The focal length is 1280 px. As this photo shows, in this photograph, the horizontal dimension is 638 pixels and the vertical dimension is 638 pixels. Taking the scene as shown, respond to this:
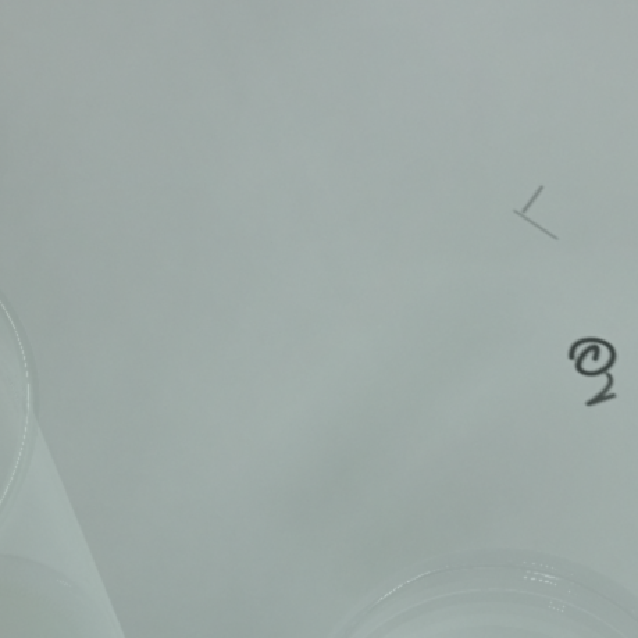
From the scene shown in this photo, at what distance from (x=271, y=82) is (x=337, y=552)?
0.495 ft

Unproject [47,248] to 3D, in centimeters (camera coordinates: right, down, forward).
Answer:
(-6.9, -1.8, 33.5)

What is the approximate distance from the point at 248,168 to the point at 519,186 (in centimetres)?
7.3

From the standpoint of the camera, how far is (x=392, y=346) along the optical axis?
311 millimetres

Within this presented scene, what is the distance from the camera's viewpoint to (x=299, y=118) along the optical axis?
361mm

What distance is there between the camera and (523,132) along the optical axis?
35.4 centimetres

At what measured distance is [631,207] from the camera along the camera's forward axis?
1.103 feet

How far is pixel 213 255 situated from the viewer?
332 mm

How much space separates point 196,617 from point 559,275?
4.94 inches

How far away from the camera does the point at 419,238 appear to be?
0.33 metres

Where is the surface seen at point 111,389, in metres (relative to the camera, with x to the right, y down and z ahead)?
(-0.049, 0.017, 0.307)

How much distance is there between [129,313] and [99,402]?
27 millimetres

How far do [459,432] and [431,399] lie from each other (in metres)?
0.01

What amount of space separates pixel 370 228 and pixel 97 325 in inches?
2.91

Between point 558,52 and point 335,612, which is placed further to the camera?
point 558,52

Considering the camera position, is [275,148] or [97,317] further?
[275,148]

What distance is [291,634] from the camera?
0.27 m

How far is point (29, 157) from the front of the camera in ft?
1.17

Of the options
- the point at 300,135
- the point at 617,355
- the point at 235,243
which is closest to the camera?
the point at 617,355

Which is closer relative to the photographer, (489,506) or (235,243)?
(489,506)

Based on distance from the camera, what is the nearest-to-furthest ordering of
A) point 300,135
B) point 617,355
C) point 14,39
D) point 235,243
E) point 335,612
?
1. point 335,612
2. point 617,355
3. point 235,243
4. point 300,135
5. point 14,39

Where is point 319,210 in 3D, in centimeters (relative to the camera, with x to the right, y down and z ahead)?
(0.0, -2.8, 34.0)

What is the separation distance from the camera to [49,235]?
338mm
